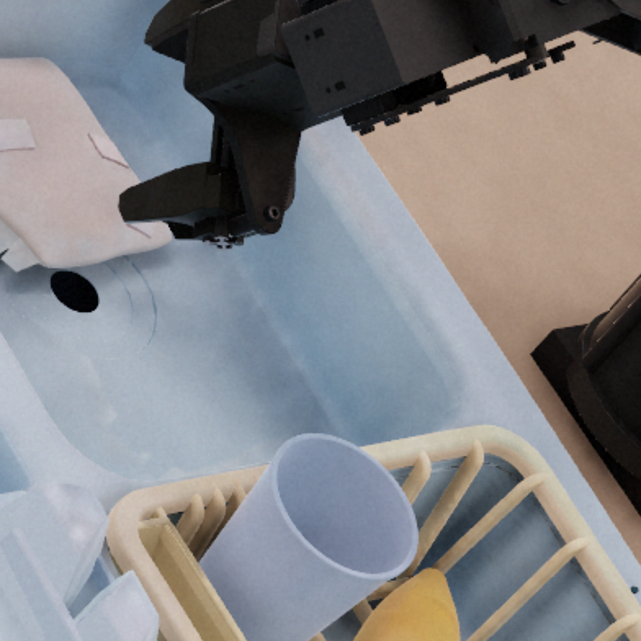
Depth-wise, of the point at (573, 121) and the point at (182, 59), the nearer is the point at (182, 59).
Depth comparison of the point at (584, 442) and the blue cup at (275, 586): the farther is the point at (584, 442).
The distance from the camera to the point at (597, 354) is 126 centimetres.
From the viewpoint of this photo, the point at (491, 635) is 105 centimetres away.
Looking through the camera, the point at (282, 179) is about 102 centimetres away.
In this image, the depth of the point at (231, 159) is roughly 103 centimetres.
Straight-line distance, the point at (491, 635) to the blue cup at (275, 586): 15 centimetres.
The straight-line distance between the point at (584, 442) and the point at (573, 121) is 20 centimetres.
